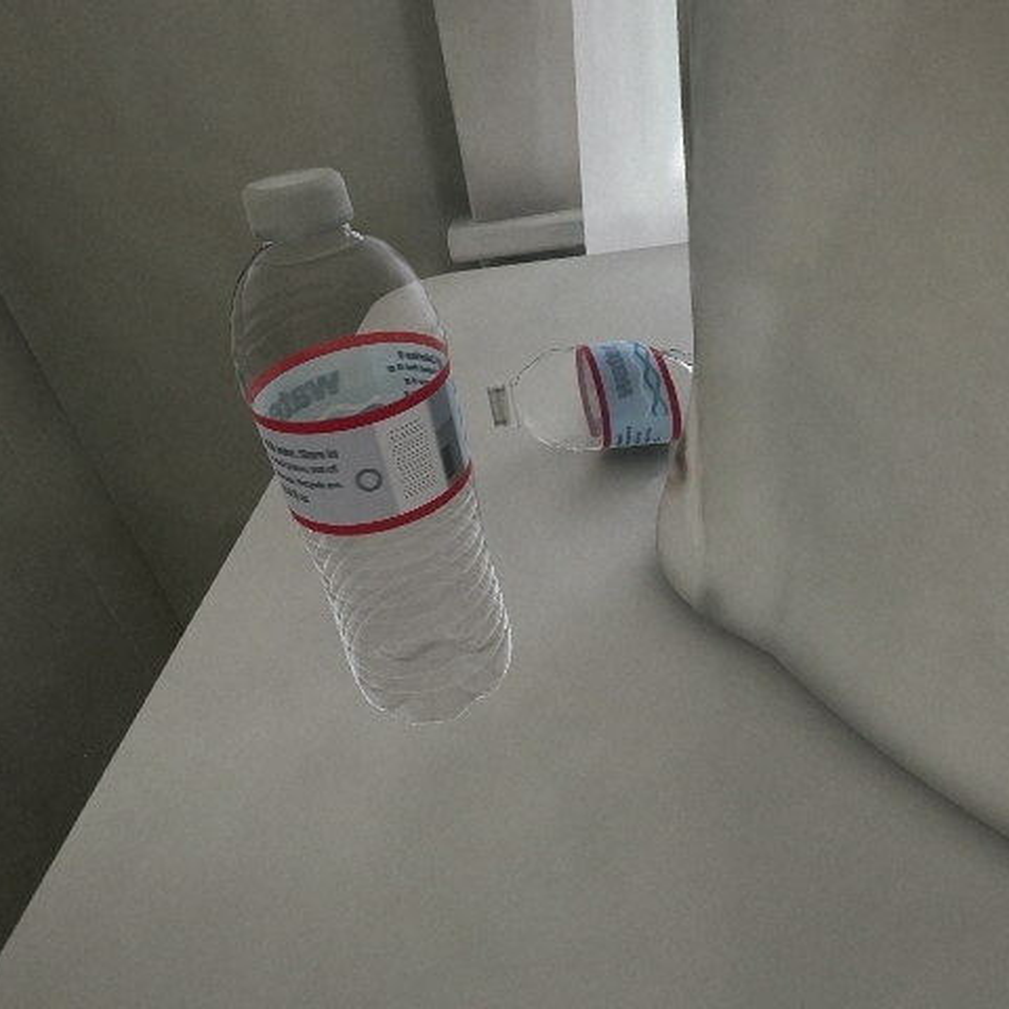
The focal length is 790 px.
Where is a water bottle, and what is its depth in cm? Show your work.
Pixel: (366, 457)
Edge pixels: (283, 496), (470, 455)
Size in pixels = √((470 − 283)² + (496 − 455)²) = 191 px
True size ≈ 6.1 cm
Distance from the camera = focal length × true size ÷ size in pixels = 790 × 6.1 ÷ 191 = 25.2 cm
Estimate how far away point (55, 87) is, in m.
0.76
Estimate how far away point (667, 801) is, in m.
0.26
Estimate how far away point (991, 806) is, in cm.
24.0
